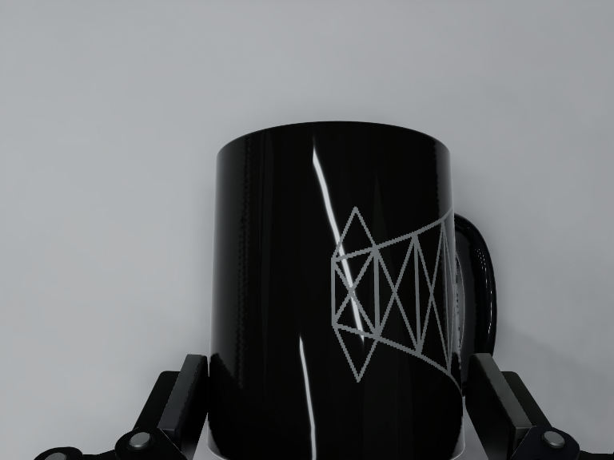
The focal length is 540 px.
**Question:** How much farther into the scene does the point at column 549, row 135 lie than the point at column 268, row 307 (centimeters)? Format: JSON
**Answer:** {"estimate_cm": 10.7}

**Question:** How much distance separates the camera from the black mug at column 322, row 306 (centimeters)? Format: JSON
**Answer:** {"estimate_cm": 14.5}

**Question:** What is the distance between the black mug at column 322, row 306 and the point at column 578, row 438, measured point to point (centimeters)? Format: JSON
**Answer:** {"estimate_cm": 16.0}

